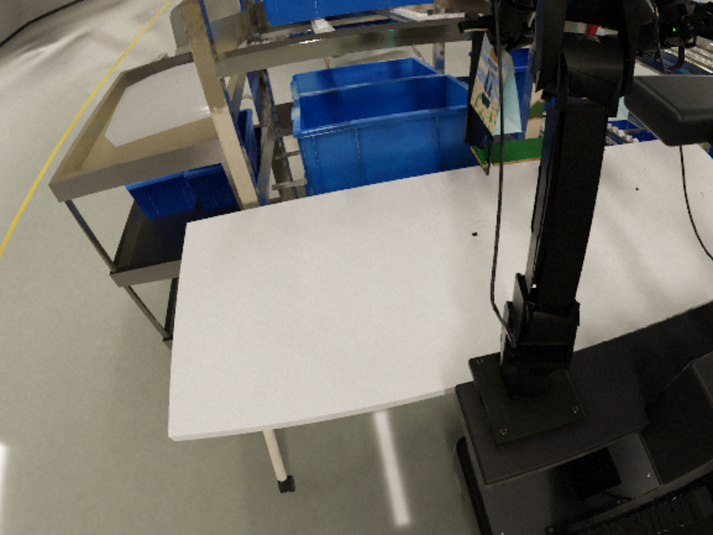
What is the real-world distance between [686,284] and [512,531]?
2.265 feet

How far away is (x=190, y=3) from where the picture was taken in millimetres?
606

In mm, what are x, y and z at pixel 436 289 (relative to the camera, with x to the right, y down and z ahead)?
(142, 40, 766)

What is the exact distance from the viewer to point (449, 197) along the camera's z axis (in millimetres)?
913

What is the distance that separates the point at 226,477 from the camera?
4.261 ft

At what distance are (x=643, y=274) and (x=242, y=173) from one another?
0.845 m

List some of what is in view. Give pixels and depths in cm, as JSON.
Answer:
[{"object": "crate", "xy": [309, 78], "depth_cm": 150.6}]

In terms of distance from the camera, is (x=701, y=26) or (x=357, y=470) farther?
(x=357, y=470)

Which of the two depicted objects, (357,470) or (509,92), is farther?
(357,470)

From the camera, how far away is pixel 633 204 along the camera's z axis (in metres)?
0.840

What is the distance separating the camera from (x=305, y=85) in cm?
152.0

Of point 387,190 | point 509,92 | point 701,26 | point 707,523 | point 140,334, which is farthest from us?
point 140,334

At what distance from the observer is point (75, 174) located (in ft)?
2.889

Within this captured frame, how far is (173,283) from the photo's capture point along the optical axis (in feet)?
5.214

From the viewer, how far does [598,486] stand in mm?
865

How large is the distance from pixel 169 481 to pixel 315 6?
153.3 cm

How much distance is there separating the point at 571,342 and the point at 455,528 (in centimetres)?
98.8

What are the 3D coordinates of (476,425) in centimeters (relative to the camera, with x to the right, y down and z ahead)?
(14.1, 19.1, 48.9)
